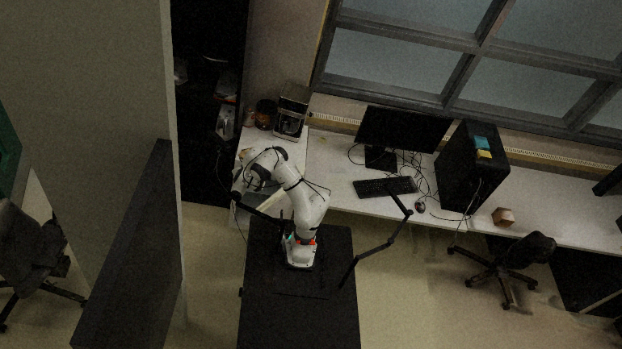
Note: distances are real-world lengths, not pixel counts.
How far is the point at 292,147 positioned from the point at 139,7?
1.910m

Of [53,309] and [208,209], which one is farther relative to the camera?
[208,209]

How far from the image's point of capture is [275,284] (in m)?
2.171

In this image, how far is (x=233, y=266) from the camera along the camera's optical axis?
122.57 inches

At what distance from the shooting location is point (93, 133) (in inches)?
53.60

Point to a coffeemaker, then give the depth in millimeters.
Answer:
(288, 102), 2684 millimeters

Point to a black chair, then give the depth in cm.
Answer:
(537, 250), 273.7 cm

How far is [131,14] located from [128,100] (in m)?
0.298

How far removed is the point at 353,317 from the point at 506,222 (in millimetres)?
1428

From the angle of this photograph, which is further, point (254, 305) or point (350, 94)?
point (350, 94)

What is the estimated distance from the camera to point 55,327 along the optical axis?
100.43 inches

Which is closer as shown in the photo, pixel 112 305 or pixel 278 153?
pixel 112 305

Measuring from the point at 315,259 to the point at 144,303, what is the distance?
1.131 m

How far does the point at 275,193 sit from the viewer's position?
2587 mm

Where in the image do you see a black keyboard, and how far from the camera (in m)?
(369, 187), 2.937 m

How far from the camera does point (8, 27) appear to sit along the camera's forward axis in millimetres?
1076

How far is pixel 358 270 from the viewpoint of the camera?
332.9 cm

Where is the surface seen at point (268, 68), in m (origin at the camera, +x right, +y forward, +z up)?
(-0.290, 2.776, 0.718)

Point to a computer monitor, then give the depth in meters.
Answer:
[397, 123], 2.864 meters

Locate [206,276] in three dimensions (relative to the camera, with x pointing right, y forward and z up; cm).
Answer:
(-79.0, 301.0, -77.5)

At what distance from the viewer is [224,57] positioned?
7.969 feet

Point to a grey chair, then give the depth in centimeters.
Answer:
(16,243), 208.4 centimeters
